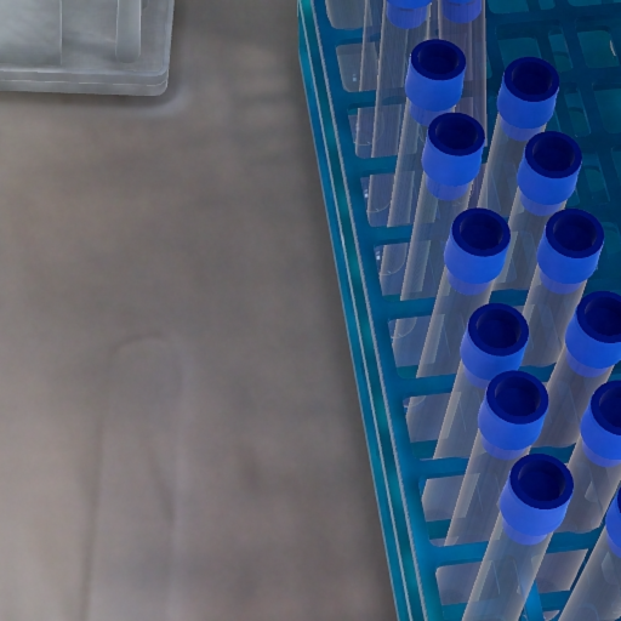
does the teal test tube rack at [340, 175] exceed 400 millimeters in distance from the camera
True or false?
true
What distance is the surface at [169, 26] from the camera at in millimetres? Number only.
610
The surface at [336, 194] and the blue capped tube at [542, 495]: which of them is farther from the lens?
surface at [336, 194]
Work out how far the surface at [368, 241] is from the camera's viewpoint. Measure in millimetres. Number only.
499
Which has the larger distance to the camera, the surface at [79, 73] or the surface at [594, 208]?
surface at [79, 73]
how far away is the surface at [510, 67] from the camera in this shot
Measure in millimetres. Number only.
464
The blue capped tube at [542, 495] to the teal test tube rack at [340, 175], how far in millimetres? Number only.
166
